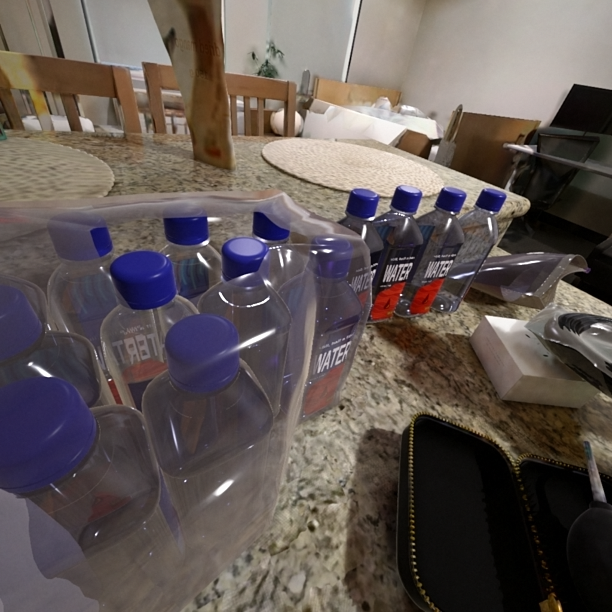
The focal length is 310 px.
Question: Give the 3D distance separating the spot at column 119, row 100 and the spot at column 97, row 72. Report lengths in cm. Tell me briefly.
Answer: I'd say 5.2 cm.

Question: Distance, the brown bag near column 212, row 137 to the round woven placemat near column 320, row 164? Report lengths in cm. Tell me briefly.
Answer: My estimate is 20.8 cm.

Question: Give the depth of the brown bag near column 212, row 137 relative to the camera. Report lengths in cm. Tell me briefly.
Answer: About 48.7 cm.

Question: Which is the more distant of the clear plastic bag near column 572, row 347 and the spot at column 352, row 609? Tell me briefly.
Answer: My answer is the clear plastic bag near column 572, row 347.

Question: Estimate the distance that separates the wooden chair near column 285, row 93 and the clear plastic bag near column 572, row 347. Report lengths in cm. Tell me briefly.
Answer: Around 107.4 cm, point to point.

